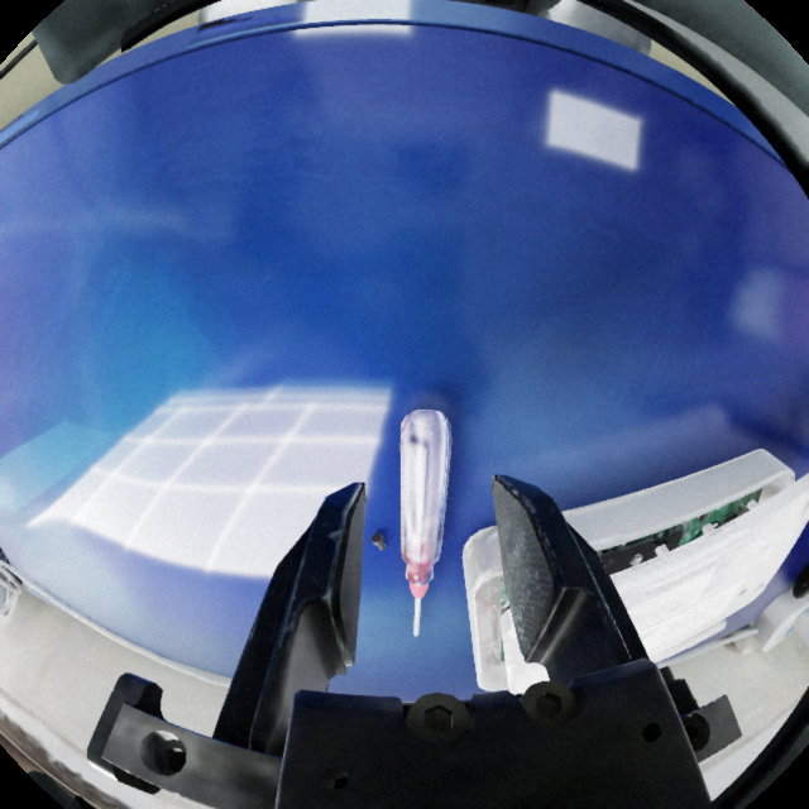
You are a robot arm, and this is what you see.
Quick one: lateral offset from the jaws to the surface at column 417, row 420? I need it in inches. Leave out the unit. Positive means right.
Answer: -0.1
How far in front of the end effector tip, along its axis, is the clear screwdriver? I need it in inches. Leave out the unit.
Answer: 0.4
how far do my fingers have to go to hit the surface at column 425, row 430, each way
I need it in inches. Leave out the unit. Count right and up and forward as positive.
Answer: [+0.0, +0.5, +0.5]
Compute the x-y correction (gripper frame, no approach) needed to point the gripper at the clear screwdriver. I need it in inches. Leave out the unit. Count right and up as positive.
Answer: [+0.0, -1.2]
